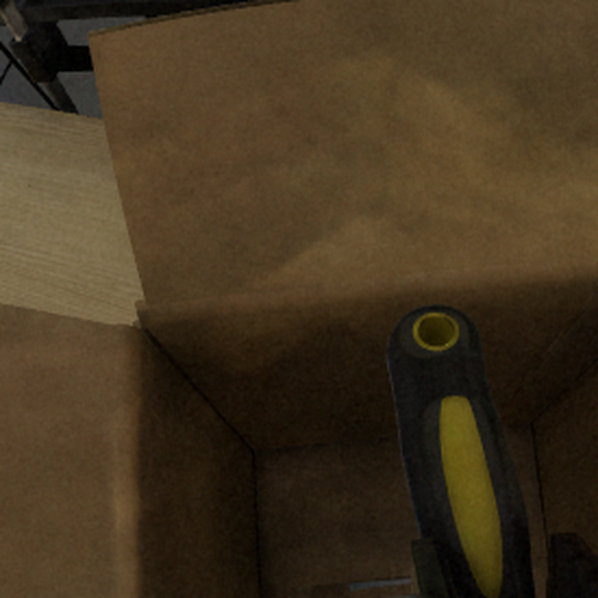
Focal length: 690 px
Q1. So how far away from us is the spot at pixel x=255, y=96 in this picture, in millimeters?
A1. Close to 207 millimeters.

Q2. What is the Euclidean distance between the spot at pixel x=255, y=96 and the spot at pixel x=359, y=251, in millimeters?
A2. It's about 62 millimeters.

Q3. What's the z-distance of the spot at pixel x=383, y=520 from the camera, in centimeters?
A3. 45.0 centimeters, roughly.

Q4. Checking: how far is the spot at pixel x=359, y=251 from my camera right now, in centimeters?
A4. Somewhere near 23.0 centimeters.

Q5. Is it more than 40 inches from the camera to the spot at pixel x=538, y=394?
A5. No.

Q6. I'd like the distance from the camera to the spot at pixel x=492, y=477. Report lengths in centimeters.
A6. 16.1 centimeters from the camera.

